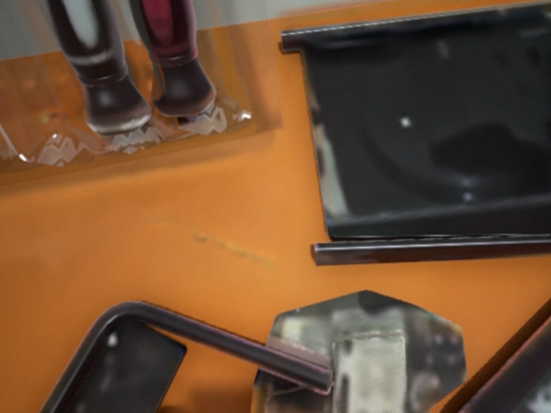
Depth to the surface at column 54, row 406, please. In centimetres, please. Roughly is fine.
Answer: The distance from the camera to the surface at column 54, row 406 is 13 centimetres.
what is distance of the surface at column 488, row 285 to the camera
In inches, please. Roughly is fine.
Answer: Along the camera's viewing axis, the surface at column 488, row 285 is 6 inches out.
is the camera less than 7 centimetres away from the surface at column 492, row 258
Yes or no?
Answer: No.
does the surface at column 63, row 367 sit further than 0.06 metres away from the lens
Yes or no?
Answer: Yes.
